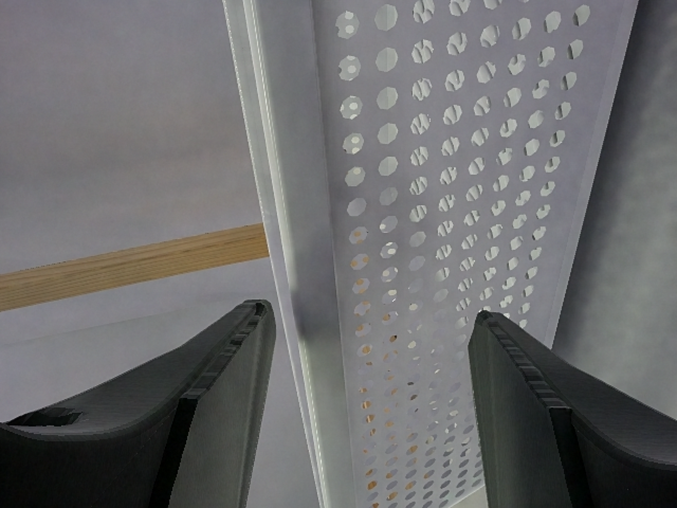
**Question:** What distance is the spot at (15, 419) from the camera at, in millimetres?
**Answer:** ~79 millimetres

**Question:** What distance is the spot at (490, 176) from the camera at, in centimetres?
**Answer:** ~16.3 centimetres

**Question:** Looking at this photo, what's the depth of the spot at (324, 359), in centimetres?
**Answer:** ~15.6 centimetres

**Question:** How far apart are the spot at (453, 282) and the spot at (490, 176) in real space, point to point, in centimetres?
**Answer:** ~3.3 centimetres

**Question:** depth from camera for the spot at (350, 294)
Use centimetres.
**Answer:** ~16.6 centimetres

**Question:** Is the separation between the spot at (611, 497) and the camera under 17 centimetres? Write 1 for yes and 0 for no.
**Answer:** 1

